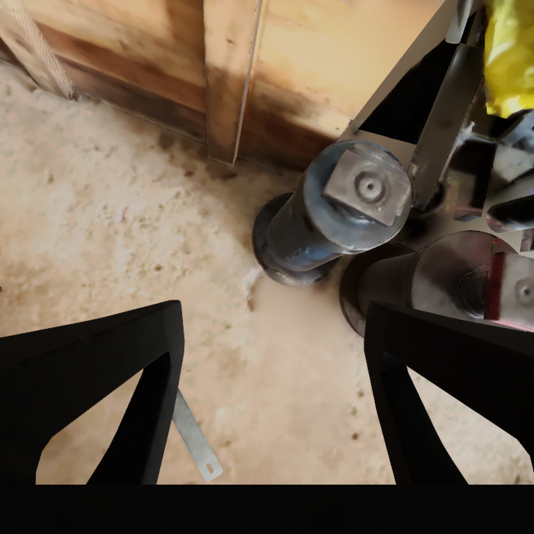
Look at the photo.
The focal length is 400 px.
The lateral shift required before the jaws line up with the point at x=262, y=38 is 6 millimetres to the left.
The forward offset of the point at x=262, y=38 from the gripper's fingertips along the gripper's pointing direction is 295 millimetres.
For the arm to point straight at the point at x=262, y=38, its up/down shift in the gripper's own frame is 101 millimetres up.
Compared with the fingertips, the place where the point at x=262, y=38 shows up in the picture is higher.
